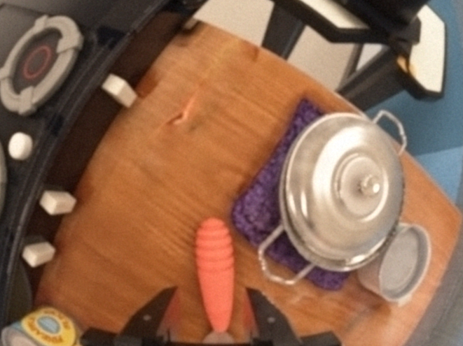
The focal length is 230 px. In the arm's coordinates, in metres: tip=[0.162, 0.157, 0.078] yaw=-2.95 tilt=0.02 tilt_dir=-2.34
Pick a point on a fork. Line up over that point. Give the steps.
Fork: at (218, 277)
Where the gripper would land: (212, 285)
Error right in the picture ≈ 0.004 m
Error up in the picture ≈ 0.006 m
Picture right, in the arm's axes = (cos(yaw), sin(yaw)) = (cos(-2.95), sin(-2.95)) = (-0.982, -0.190)
Picture up, in the arm's axes = (-sin(yaw), cos(yaw)) = (0.190, -0.982)
Move = error right × picture right + error up × picture up = 0.004 × (-0.982, -0.190) + 0.006 × (0.190, -0.982) = (-0.003, -0.007) m
Goal = tip + move = (0.162, 0.157) + (-0.003, -0.007) = (0.159, 0.150) m
Length of the move = √((-0.003)² + (-0.007)²) = 0.008 m
Lined up before moving (within 0.02 m)? 0.008 < 0.02, so yes
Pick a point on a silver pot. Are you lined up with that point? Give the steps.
Silver pot: at (299, 244)
Where the gripper would land: (212, 285)
Error right in the picture ≈ 0.053 m
Error up in the picture ≈ 0.031 m
Picture right, in the arm's axes = (cos(yaw), sin(yaw)) = (cos(-2.95), sin(-2.95)) = (-0.982, -0.190)
Picture up, in the arm's axes = (-sin(yaw), cos(yaw)) = (0.190, -0.982)
Move = error right × picture right + error up × picture up = 0.053 × (-0.982, -0.190) + 0.031 × (0.190, -0.982) = (-0.046, -0.041) m
Goal = tip + move = (0.162, 0.157) + (-0.046, -0.041) = (0.116, 0.116) m
Length of the move = √((-0.046)² + (-0.041)²) = 0.062 m
Lined up (within 0.02 m)? 0.062 ≥ 0.02, so no
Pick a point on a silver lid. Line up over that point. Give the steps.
Silver lid: at (323, 203)
Where the gripper would land: (212, 285)
Error right in the picture ≈ 0.063 m
Error up in the picture ≈ 0.056 m
Picture right, in the arm's axes = (cos(yaw), sin(yaw)) = (cos(-2.95), sin(-2.95)) = (-0.982, -0.190)
Picture up, in the arm's axes = (-sin(yaw), cos(yaw)) = (0.190, -0.982)
Move = error right × picture right + error up × picture up = 0.063 × (-0.982, -0.190) + 0.056 × (0.190, -0.982) = (-0.051, -0.067) m
Goal = tip + move = (0.162, 0.157) + (-0.051, -0.067) = (0.111, 0.090) m
Length of the move = √((-0.051)² + (-0.067)²) = 0.084 m
Lined up before moving (within 0.02 m)? 0.084 ≥ 0.02, so no
